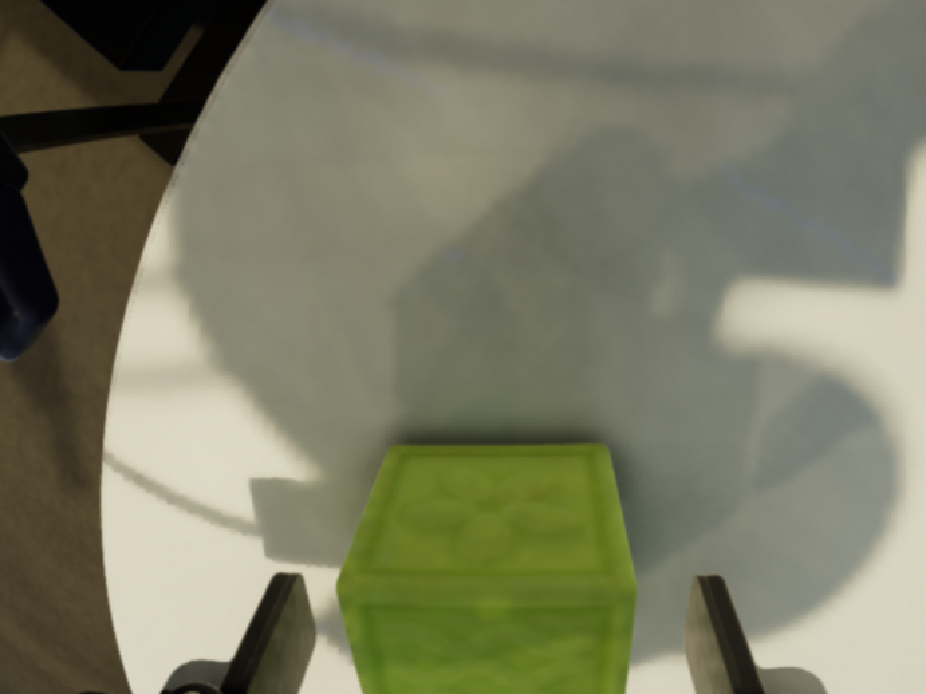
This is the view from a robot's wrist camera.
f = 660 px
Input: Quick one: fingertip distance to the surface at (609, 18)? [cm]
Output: 12.6
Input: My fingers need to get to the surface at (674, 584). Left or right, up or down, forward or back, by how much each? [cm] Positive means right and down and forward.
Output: 4.8, 2.2, 1.9
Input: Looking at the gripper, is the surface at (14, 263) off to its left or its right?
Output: left
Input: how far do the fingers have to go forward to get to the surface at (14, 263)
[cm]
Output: 3.5
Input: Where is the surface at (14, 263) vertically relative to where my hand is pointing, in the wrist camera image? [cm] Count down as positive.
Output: -7.1
